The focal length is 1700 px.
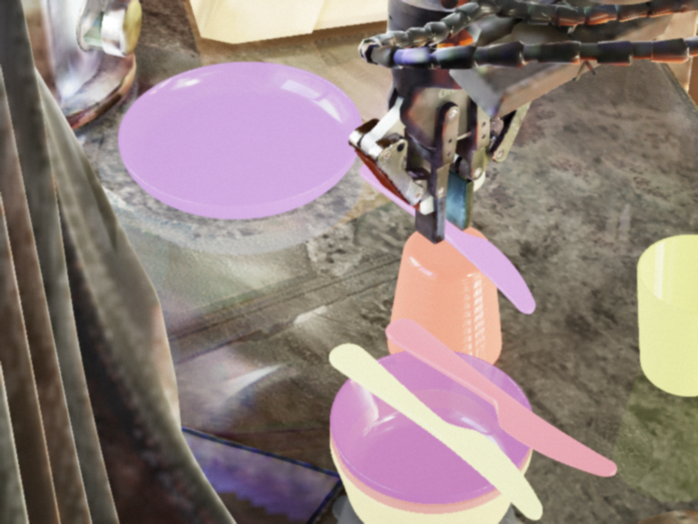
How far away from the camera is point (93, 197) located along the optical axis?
34.94 inches

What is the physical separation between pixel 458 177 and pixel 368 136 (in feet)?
0.297

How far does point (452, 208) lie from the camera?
106.8 centimetres

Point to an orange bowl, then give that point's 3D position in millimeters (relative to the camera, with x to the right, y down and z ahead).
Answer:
(460, 508), at (63, 139, 963)

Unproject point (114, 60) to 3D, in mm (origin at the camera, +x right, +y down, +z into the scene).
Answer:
(-188, -162, 1368)

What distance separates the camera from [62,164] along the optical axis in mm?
838

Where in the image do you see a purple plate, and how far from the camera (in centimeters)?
[244, 167], 128.8 centimeters

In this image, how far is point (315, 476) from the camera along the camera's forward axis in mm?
1049

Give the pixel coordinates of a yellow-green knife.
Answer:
(473, 445)

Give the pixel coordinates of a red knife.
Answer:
(589, 460)

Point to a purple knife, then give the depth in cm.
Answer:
[497,275], 103.0 cm

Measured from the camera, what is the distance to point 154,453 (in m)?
0.889

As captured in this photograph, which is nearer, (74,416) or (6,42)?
(6,42)

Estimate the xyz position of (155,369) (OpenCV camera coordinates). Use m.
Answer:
(-0.105, 0.058, 0.924)

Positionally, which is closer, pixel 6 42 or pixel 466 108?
pixel 6 42

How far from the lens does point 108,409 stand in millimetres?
873

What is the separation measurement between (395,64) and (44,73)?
57.9 cm

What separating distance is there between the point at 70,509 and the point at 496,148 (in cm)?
42.5

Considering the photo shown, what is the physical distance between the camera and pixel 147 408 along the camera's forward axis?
0.885 meters

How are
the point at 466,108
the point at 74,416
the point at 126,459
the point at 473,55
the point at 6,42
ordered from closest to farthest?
the point at 6,42 → the point at 473,55 → the point at 74,416 → the point at 126,459 → the point at 466,108

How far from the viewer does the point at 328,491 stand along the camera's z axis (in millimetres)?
1039

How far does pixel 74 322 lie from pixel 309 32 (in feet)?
2.069
